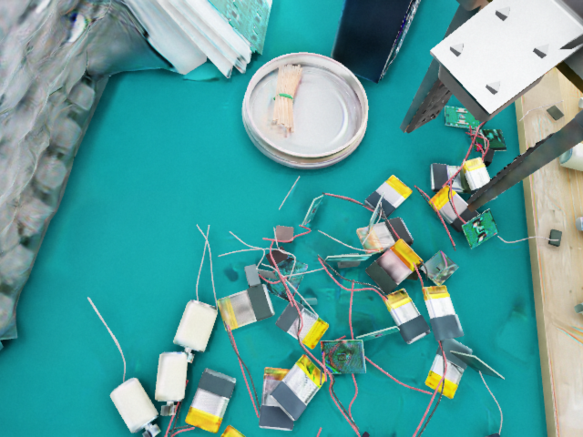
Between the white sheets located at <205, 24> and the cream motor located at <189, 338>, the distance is 20.8 cm.
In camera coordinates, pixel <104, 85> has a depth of 32.1 cm.
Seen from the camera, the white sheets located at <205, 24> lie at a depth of 30.1 cm.
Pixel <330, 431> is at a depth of 25.6 cm.
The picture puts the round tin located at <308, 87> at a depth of 33.5 cm.
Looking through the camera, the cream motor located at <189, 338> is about 25.4 cm away.
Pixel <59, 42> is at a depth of 25.7 cm.
